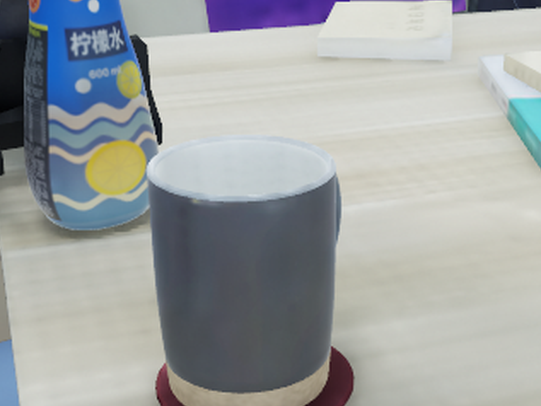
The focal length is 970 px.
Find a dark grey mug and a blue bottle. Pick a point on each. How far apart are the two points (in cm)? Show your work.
Dark grey mug: at (272, 359), depth ≈ 40.4 cm
Blue bottle: at (84, 33), depth ≈ 54.7 cm
Offset across the image ≈ 20.6 cm
Depth offset = 54.7 - 40.4 = 14.3 cm
Distance = sqrt(offset across the image^2 + depth offset^2) = sqrt(20.6^2 + 14.3^2) = 25.1 cm
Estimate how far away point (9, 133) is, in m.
0.652
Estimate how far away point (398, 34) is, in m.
0.989
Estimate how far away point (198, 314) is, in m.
0.395
